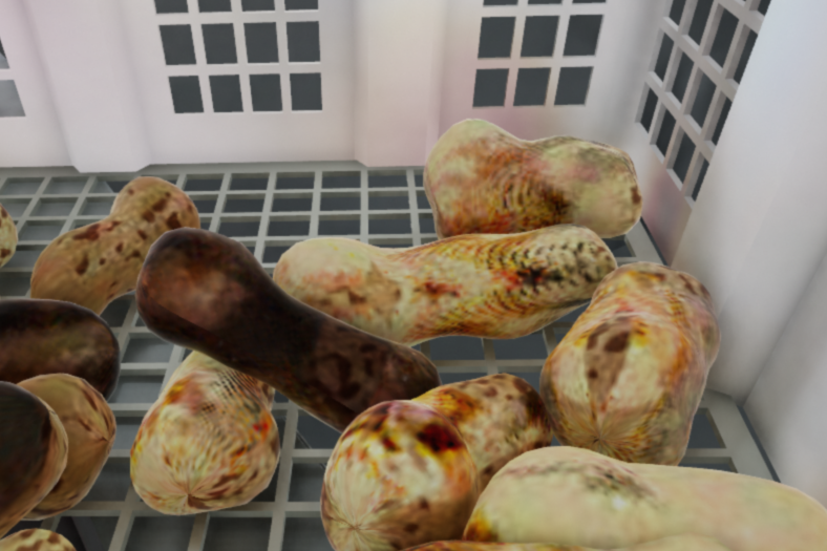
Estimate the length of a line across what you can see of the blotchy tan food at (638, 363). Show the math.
True size ≈ 3.2 cm
Opposite edges: (563, 339), (705, 385)
Size in pixels = √((705 - 563)² + (385 - 339)²) = 149 px
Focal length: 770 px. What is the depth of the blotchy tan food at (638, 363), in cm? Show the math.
Depth = focal length · true size / size in pixels = 770 · 3.2 / 149 = 16.5 cm
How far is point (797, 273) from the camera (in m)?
0.170
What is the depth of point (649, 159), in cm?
26.6
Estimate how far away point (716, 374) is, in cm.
19.3
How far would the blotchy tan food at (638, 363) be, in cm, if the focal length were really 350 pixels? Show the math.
Depth = focal length · true size / size in pixels = 350 · 3.2 / 149 = 7.5 cm
